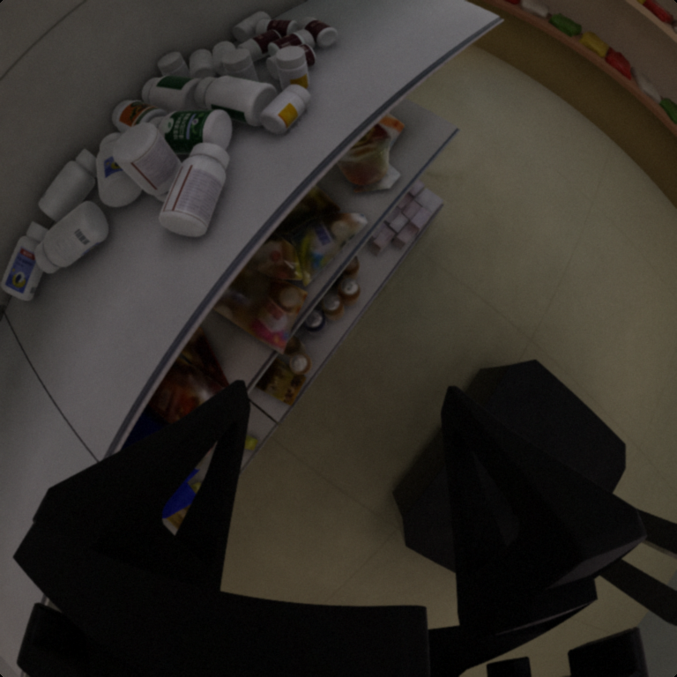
In this image, the depth of the white bottle at <133, 152> is roughly 8.2 inches.
Measured point to point, the small drink bottle at <352, 292> and the snack bag at <258, 293> are 12.7 inches apart.
Straight-line distance, the surface at <364, 338> to the white bottle at <133, 152>: 35.3 inches.
Between the small drink bottle at <352, 292> and the snack bag at <258, 293>, the object deeper in the scene is the small drink bottle.
